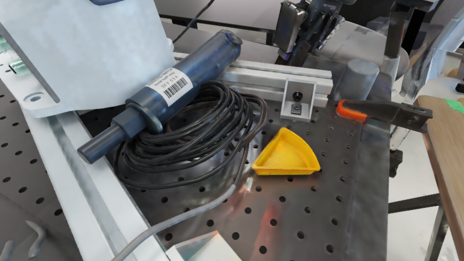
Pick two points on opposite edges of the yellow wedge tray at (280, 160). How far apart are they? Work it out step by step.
True span ≈ 4.9 cm
Edges: (266, 145), (302, 174)
Span in pixels = √((302 - 266)² + (174 - 145)²) = 46 px
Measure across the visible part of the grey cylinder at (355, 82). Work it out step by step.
True span ≈ 4.5 cm
Edges: (341, 76), (370, 89)
Span in pixels = √((370 - 341)² + (89 - 76)²) = 32 px
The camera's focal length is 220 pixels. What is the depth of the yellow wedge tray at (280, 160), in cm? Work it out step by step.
Distance from the camera = focal length · true span / span in pixels = 220 · 4.9 / 46 = 23.4 cm
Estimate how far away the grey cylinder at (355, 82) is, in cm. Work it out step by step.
Distance from the camera = focal length · true span / span in pixels = 220 · 4.5 / 32 = 30.9 cm
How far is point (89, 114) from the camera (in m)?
0.289
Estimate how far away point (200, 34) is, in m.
0.514
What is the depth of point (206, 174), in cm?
18.2
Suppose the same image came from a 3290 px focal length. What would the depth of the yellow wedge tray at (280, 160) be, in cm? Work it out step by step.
Distance from the camera = focal length · true span / span in pixels = 3290 · 4.9 / 46 = 350.5 cm
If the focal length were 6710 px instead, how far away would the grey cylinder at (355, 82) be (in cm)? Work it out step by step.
Distance from the camera = focal length · true span / span in pixels = 6710 · 4.5 / 32 = 943.6 cm
